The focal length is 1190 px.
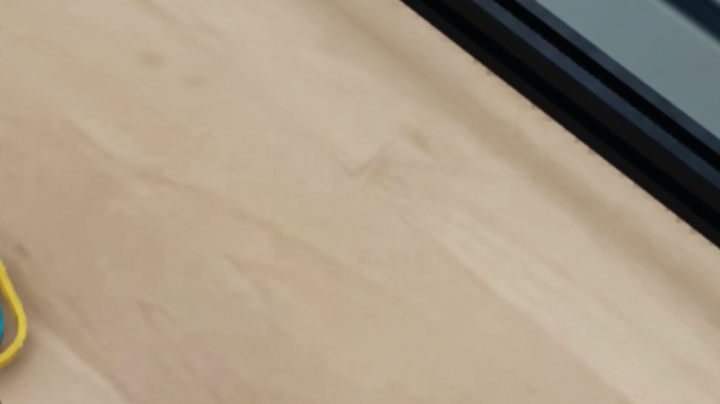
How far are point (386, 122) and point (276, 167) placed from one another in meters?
0.040

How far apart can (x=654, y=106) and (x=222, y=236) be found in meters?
0.140

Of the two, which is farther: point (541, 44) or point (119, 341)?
point (541, 44)

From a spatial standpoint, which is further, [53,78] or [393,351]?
[53,78]

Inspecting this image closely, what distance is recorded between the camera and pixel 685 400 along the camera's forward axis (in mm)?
331

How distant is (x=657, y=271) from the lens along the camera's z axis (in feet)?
1.163

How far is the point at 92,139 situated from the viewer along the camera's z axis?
0.333 m

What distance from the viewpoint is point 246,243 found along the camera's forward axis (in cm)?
32.6

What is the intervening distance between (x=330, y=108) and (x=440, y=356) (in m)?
0.086

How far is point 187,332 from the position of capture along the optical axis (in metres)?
0.307

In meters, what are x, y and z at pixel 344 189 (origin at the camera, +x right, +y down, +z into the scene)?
(-0.004, -0.003, 0.344)

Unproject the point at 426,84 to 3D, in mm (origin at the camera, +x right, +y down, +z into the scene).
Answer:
(21, -37, 375)

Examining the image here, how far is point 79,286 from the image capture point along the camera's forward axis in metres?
0.307

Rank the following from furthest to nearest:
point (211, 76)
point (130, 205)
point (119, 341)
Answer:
point (211, 76)
point (130, 205)
point (119, 341)

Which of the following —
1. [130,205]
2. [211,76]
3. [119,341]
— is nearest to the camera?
[119,341]

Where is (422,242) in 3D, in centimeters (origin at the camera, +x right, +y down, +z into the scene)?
(1.8, 1.2, 34.0)

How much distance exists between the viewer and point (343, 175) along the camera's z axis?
347mm

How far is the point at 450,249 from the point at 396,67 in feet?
0.223

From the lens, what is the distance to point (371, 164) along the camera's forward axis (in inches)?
13.84

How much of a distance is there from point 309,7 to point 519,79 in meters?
0.072

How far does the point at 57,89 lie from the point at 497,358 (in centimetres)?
14.6

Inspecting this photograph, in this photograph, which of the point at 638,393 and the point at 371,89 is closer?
the point at 638,393

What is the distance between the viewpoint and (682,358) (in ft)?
1.112
